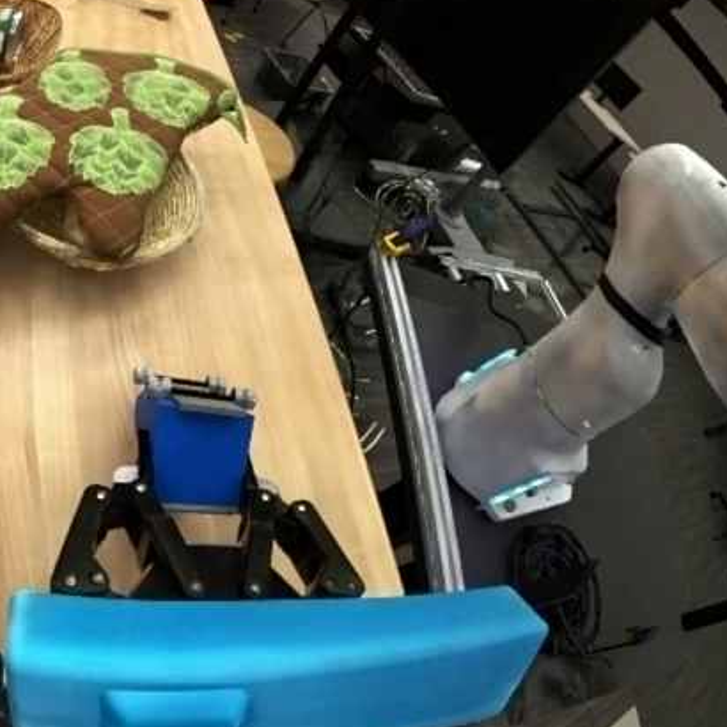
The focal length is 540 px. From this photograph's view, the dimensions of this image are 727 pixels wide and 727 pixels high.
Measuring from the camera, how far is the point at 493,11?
127.3cm

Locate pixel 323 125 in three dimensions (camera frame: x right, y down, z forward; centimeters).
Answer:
(-11.3, -83.4, 176.5)

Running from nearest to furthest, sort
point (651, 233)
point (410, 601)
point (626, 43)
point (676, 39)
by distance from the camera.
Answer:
point (410, 601), point (651, 233), point (676, 39), point (626, 43)

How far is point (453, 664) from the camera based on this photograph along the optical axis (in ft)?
0.374

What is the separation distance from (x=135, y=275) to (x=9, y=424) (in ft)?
0.510

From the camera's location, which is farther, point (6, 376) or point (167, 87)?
point (167, 87)

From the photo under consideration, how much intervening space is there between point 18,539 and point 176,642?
225mm

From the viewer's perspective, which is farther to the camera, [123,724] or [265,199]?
[265,199]

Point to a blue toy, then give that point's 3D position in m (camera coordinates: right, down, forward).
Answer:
(188, 472), at (-0.084, 0.052, 0.246)

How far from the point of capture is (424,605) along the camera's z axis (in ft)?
0.413

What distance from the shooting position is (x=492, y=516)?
22.49 inches

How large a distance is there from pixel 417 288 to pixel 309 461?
43.6cm

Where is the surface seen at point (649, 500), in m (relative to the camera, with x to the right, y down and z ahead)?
(0.511, 0.217, 0.843)

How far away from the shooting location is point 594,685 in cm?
55.5

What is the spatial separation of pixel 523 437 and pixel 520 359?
0.256 feet

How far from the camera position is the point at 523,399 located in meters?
0.507

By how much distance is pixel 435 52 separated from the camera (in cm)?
145.4

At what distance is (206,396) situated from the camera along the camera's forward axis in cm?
26.4
